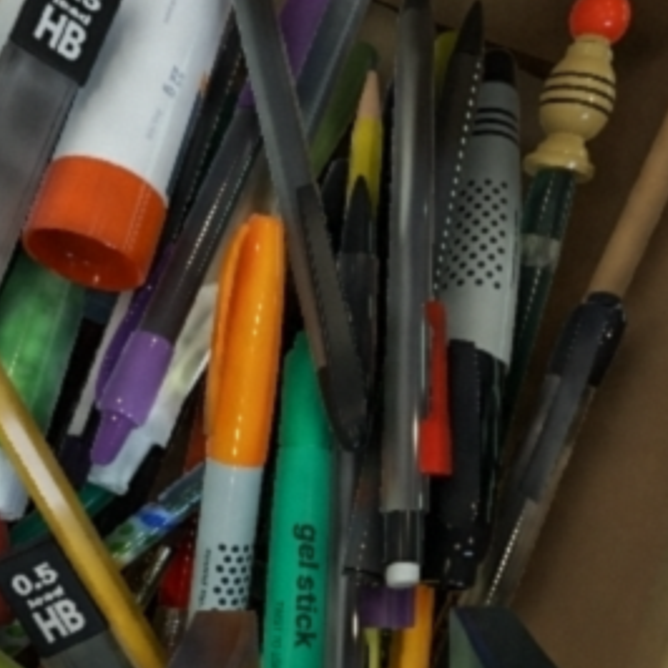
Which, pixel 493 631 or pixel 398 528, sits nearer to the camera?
pixel 493 631

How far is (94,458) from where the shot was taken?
155 millimetres

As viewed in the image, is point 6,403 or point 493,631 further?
point 6,403

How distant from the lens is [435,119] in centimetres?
18.9

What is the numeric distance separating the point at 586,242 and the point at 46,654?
16.0 centimetres

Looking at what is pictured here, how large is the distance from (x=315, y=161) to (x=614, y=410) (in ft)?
0.32

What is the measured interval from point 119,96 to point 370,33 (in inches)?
3.51

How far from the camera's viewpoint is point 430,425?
0.492 ft

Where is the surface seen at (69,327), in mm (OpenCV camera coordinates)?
(-60, 0, 180)

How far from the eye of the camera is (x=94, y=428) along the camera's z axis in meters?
0.17

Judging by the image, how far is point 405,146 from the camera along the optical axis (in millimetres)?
178

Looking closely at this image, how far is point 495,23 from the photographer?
224 millimetres

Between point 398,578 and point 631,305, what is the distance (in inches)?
3.01

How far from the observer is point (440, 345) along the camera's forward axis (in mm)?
158

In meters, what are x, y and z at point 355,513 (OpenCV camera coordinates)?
(0.004, 0.036, 0.154)

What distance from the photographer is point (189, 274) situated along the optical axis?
0.551 feet
